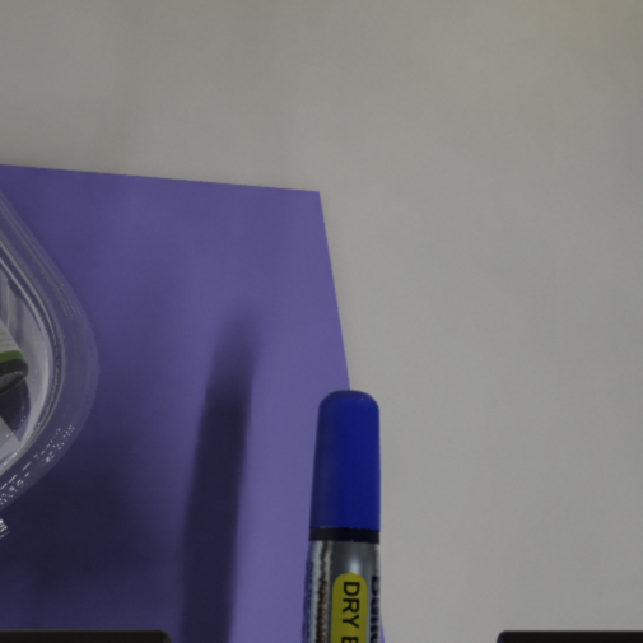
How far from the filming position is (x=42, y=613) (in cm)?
19.9

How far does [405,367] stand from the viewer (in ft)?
0.929

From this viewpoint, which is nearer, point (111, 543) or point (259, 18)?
point (111, 543)

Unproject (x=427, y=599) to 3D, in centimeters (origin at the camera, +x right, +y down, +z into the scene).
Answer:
(4.4, 11.5, 24.7)

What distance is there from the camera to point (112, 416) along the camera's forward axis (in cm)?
22.9

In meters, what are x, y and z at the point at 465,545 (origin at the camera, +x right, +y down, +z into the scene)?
(0.063, 0.098, 0.262)

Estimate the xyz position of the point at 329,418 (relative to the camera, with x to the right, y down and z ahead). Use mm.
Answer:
(2, 25, 157)

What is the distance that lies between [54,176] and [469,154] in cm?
21.6

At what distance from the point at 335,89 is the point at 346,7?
0.061 m

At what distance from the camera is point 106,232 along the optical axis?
0.835 ft

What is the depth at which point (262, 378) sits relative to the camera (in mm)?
255

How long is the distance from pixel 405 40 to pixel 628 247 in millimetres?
180

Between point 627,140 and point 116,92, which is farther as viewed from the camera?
point 627,140

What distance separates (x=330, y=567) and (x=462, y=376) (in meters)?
0.169

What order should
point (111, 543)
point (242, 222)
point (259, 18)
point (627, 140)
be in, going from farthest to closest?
point (627, 140)
point (259, 18)
point (242, 222)
point (111, 543)

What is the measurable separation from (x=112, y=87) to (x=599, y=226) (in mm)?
277

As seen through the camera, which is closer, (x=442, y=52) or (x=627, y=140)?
(x=442, y=52)

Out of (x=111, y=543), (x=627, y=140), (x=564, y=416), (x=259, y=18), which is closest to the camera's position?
(x=111, y=543)

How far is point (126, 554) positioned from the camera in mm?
214

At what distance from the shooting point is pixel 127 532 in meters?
0.217

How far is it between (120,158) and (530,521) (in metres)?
0.247

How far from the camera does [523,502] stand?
0.279 metres

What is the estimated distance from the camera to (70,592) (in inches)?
8.04
